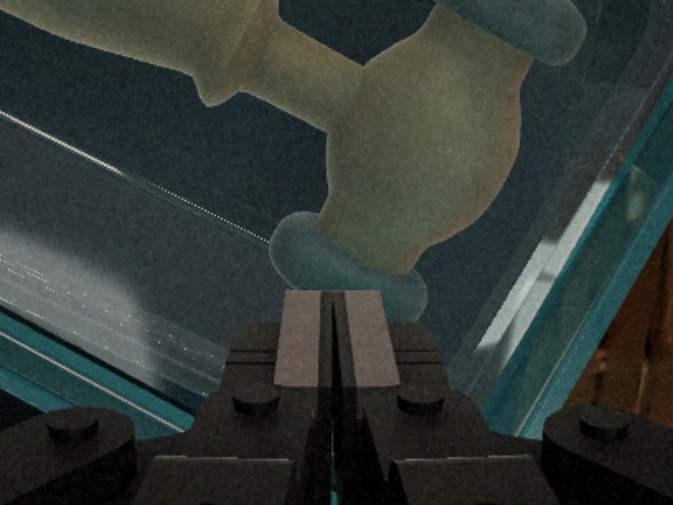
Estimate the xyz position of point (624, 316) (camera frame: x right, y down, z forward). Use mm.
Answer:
(233, 51, 881)

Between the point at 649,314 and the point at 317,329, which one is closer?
the point at 317,329

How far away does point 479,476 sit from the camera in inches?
3.58

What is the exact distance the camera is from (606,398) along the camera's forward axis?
901 millimetres

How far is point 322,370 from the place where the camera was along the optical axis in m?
0.127

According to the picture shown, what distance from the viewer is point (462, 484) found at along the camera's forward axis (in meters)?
0.090

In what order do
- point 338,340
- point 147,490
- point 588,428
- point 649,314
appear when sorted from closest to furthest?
point 147,490 → point 588,428 → point 338,340 → point 649,314

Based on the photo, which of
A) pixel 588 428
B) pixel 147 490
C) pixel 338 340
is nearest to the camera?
pixel 147 490

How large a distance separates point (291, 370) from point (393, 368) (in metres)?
0.012

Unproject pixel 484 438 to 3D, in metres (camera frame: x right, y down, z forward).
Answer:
(0.015, 0.018, 0.109)

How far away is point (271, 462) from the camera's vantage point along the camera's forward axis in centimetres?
9.3

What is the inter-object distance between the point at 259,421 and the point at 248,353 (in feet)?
0.101

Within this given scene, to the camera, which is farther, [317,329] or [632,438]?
[317,329]

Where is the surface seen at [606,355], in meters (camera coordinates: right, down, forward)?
(0.220, 0.084, 0.890)

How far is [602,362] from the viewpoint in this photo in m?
0.892

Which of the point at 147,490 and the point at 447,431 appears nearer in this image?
the point at 147,490

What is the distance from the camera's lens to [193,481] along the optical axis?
0.090m

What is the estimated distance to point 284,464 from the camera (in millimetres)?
93

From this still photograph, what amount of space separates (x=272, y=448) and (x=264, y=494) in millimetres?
18

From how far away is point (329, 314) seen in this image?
0.477 ft

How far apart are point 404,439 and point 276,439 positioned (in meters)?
0.013

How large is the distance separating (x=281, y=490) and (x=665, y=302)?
2.176 ft
